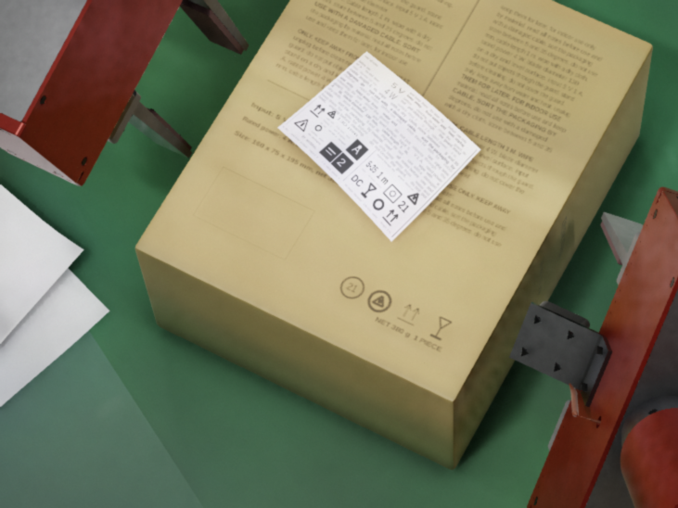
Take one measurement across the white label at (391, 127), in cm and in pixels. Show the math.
True size: about 6.1 cm
Edge pixels: (336, 183), (422, 97)
Size in the image = sqrt((422 - 336)^2 + (183 - 97)^2) = 122 px
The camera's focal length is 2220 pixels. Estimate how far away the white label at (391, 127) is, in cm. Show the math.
Depth = focal length * true size / size in the image = 2220 * 6.1 / 122 = 111.0 cm
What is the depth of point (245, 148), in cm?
107.4
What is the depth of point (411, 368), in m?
1.030
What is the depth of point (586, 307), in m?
1.135
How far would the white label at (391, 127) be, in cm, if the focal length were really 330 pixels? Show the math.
Depth = focal length * true size / size in the image = 330 * 6.1 / 122 = 16.5 cm
